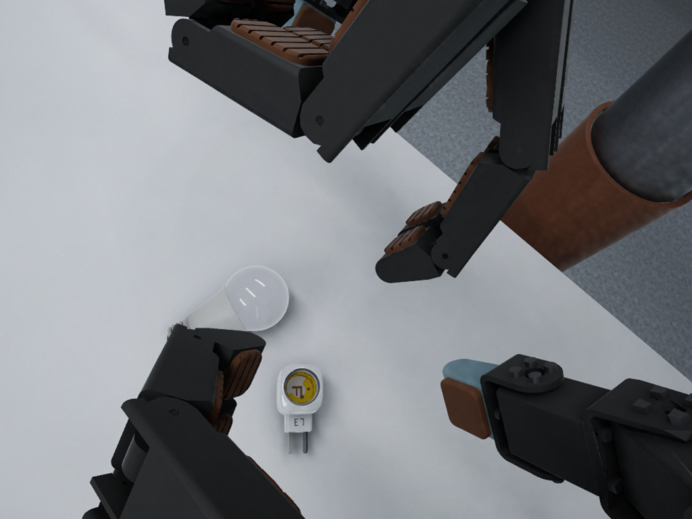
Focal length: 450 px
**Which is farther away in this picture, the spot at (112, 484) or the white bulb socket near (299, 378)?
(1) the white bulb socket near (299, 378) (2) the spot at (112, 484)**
1

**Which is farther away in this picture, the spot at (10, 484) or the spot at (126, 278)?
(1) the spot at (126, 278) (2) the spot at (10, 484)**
1

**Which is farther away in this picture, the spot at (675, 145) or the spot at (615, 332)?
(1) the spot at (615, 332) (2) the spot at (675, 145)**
1

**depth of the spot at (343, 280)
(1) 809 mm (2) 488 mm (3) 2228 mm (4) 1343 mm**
2

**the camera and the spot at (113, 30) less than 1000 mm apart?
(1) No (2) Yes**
2

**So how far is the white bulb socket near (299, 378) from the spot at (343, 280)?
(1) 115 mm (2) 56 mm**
1

